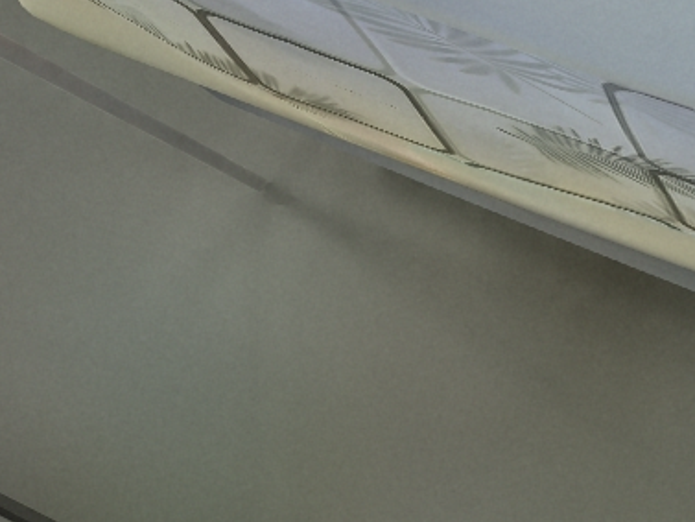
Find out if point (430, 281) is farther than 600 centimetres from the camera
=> Nope.
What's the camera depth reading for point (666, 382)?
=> 229 centimetres.
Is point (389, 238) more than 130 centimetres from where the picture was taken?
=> Yep.
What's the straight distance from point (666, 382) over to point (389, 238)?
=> 45 centimetres.
